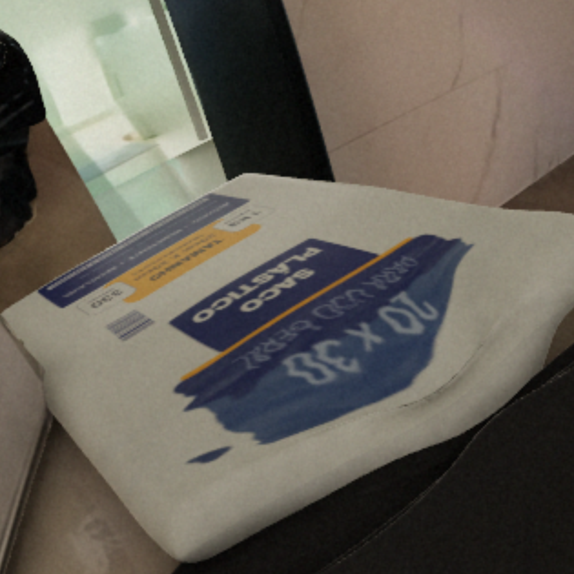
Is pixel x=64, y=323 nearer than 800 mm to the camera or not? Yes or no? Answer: Yes.
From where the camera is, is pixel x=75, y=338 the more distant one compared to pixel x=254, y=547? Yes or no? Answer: Yes.
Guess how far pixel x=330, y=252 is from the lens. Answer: ~333 mm.
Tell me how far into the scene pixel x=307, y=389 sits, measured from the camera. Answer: ~248 mm.
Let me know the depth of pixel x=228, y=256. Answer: ~371 mm.
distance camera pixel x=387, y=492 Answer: ~211 mm.
